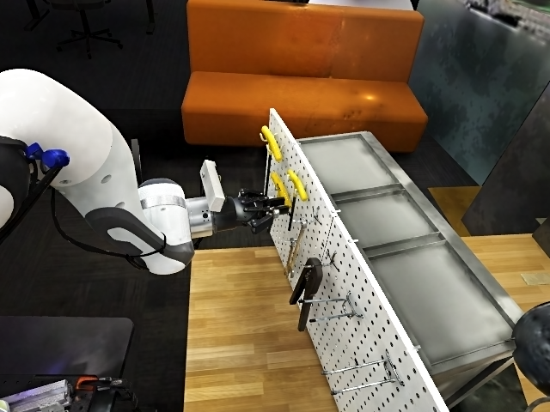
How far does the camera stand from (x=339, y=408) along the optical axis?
81.4cm

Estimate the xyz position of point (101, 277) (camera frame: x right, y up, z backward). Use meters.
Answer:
(-0.898, -0.372, -1.857)

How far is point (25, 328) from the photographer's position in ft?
2.858

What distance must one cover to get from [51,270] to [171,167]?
989mm

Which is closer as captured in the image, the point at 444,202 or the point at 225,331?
the point at 225,331

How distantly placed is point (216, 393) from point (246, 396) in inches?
2.75

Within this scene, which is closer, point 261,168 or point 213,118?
point 213,118

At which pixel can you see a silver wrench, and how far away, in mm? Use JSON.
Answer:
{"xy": [303, 225], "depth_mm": 766}

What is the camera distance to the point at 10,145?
0.316m

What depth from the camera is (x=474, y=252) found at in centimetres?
118.4

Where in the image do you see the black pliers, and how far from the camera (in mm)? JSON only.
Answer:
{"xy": [311, 287], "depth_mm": 719}

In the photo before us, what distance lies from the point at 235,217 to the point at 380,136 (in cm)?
200.0

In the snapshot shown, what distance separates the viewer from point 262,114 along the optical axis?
237.9 centimetres

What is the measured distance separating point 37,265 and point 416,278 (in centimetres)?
196.0

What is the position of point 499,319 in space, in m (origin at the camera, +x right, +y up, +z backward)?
(0.364, -0.184, -0.580)

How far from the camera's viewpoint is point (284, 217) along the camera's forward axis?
1005 mm

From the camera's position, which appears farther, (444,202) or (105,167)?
(444,202)

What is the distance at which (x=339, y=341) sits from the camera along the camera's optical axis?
758 millimetres

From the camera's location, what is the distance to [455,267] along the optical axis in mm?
649
